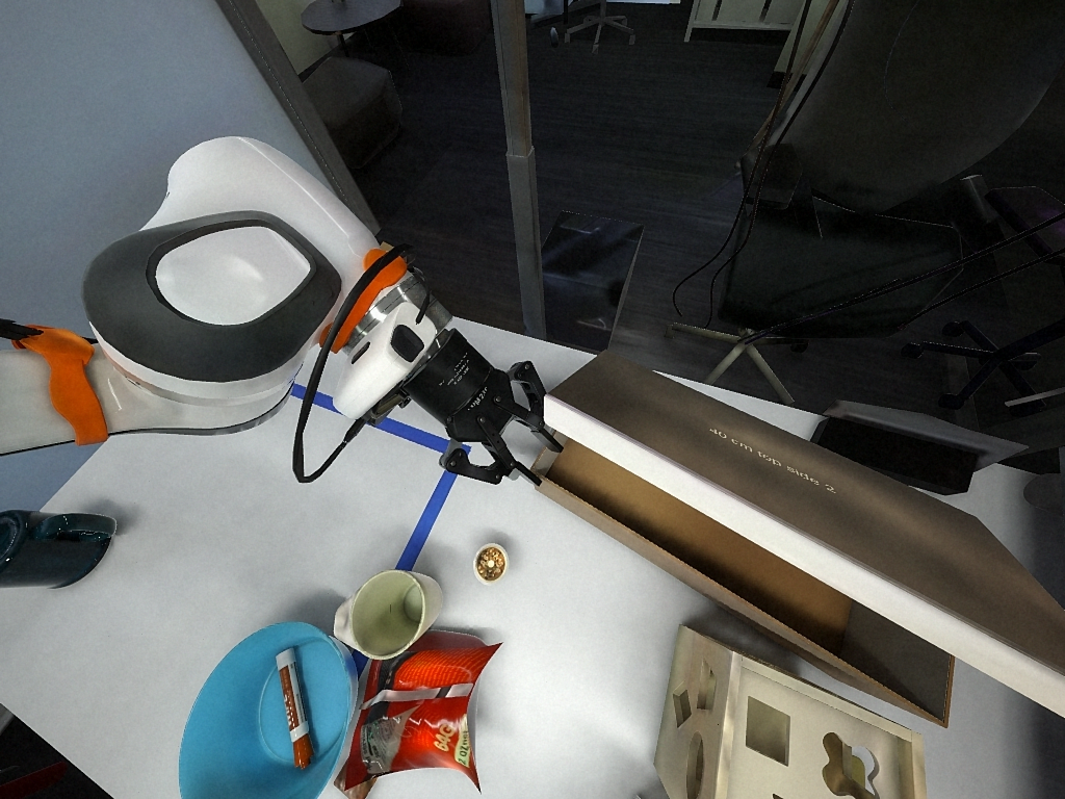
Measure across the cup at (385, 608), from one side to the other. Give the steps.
Physical size ≈ 8.5 cm
Edges: (362, 585), (416, 639)
Apparent size = √((416 − 362)² + (639 − 585)²) = 76 px
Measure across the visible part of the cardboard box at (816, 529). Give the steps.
Physical size ≈ 21.1 cm
Edges: (768, 636), (849, 458)
Apparent size = √((849 − 768)² + (636 − 458)²) = 196 px
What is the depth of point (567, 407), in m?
0.292
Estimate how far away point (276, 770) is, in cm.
37.2
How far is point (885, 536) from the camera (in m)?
0.262
